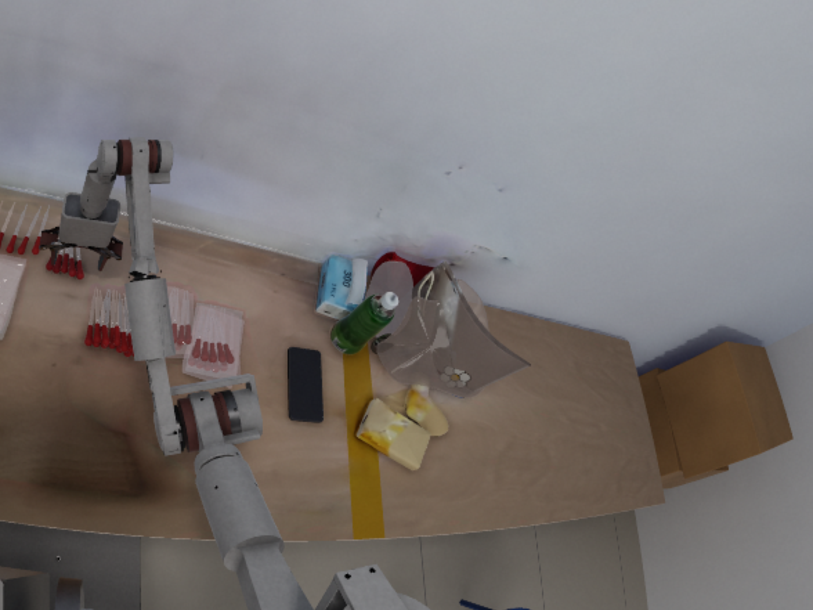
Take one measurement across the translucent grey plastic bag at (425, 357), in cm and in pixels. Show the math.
Real size: about 13.8 cm
Endpoints: (390, 375), (449, 345)
Size in the image = sqrt((449 - 390)^2 + (375 - 345)^2) = 66 px
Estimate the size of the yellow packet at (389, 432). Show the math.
Real size: about 14.8 cm
Endpoints: (363, 415), (424, 454)
Size in the image = sqrt((424 - 363)^2 + (454 - 415)^2) = 72 px
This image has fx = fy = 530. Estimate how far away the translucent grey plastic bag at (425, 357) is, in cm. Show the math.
Distance = focal length * real size / size in the image = 530 * 13.8 / 66 = 110.8 cm
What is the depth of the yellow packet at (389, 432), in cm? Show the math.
Distance = focal length * real size / size in the image = 530 * 14.8 / 72 = 108.9 cm
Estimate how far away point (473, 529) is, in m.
1.04
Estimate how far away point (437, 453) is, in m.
1.08
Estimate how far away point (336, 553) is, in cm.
162.2
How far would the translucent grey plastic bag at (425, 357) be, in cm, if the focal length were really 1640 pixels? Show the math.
Distance = focal length * real size / size in the image = 1640 * 13.8 / 66 = 342.9 cm
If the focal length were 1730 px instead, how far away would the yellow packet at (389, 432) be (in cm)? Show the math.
Distance = focal length * real size / size in the image = 1730 * 14.8 / 72 = 355.6 cm
